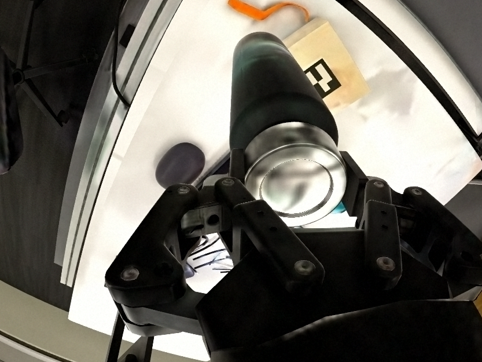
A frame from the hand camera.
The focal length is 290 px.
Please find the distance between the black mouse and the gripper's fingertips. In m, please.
0.388 metres

